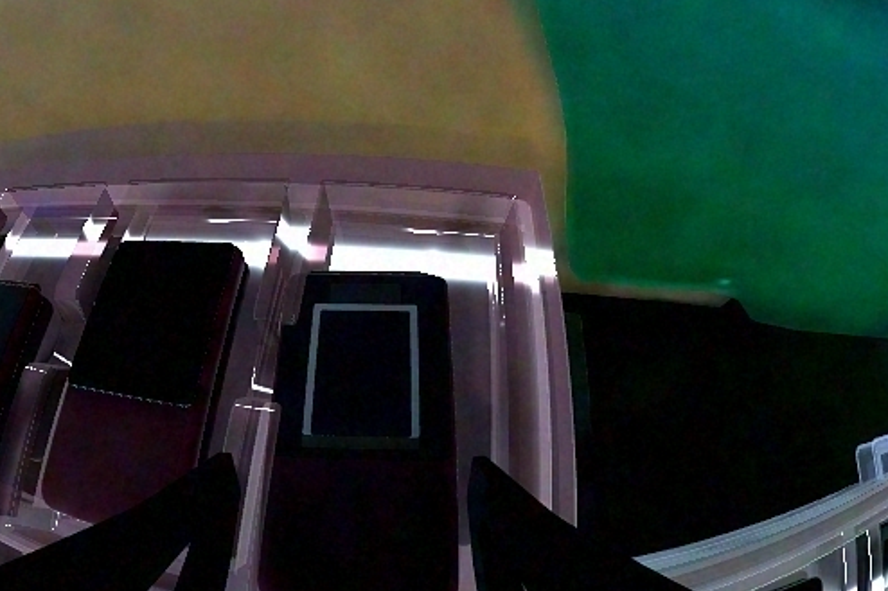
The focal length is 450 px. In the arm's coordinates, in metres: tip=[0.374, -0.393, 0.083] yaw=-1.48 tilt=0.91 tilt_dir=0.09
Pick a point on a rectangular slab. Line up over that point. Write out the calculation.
Rectangular slab: pixel (153, 335)
Where the gripper would land: (354, 484)
Offset right in the picture: about -0.065 m
Offset up in the picture: about 0.043 m
Picture right, in the arm's axes = (cos(yaw), sin(yaw)) = (cos(-1.48), sin(-1.48)) = (0.091, -0.996)
Picture up, in the arm's axes = (-sin(yaw), cos(yaw)) = (0.996, 0.091)
Move = offset right * picture right + offset up * picture up = -0.065 * (0.091, -0.996) + 0.043 * (0.996, 0.091) = (0.037, 0.069) m
New position = tip + move = (0.374, -0.393) + (0.037, 0.069) = (0.411, -0.324) m
Distance to move = sqrt(0.037^2 + 0.069^2) = 0.078 m
Lined up before the move (within 0.02 m)? 0.078 >= 0.02, so no
